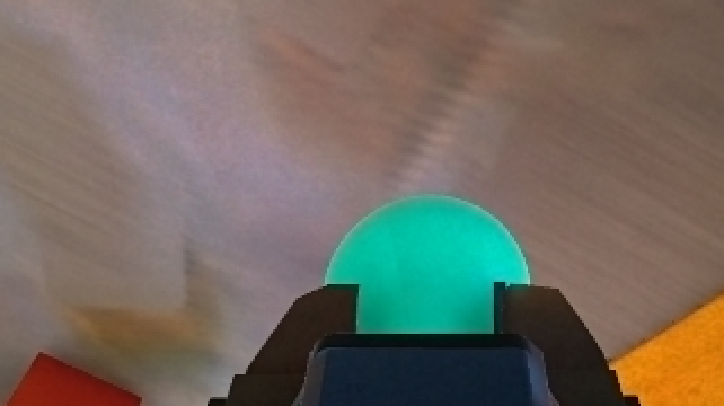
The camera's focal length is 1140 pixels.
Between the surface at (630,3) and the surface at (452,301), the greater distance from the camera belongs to the surface at (630,3).
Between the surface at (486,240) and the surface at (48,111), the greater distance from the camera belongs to the surface at (48,111).
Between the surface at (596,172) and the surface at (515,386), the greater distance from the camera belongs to the surface at (596,172).
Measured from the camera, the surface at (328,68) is 269 mm away.
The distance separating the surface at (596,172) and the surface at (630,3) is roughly 42 mm.
